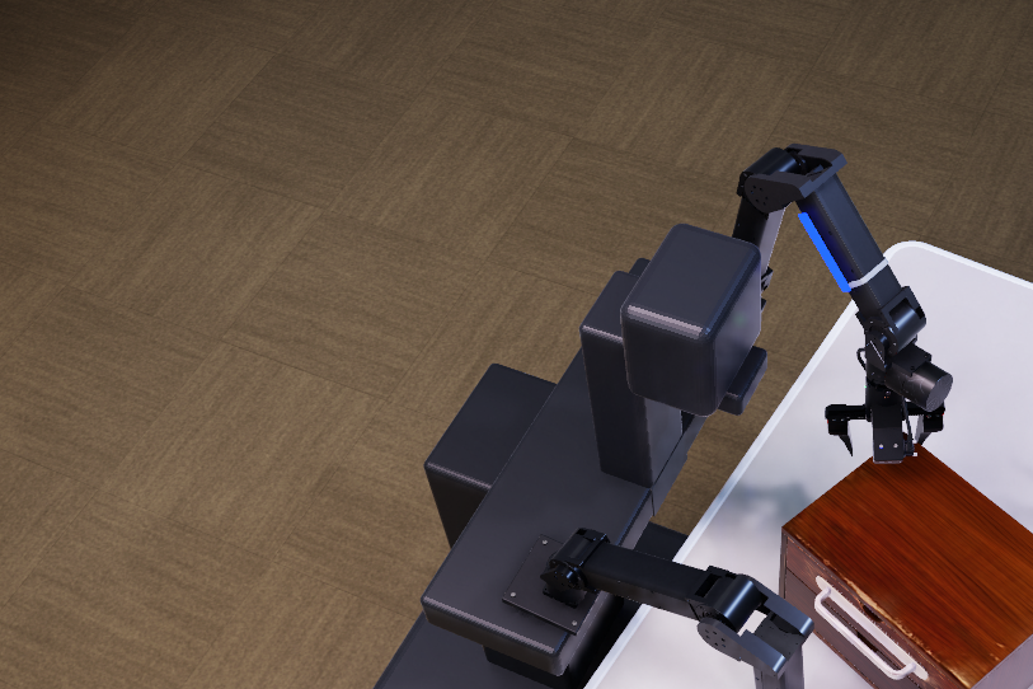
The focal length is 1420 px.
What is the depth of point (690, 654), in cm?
217.4
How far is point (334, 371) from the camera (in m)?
3.517
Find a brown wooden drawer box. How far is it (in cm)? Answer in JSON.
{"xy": [992, 615], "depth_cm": 193.2}
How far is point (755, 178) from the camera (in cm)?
189.2
